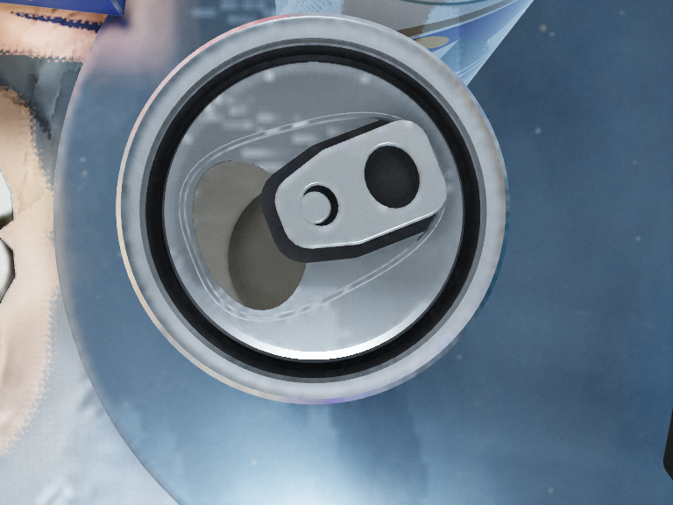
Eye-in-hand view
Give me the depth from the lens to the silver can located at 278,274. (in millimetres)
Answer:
Its depth is about 218 millimeters.
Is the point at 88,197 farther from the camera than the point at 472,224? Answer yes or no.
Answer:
yes
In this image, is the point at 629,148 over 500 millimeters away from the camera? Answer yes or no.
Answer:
no
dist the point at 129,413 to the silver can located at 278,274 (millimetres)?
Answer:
About 62 millimeters, straight-line.
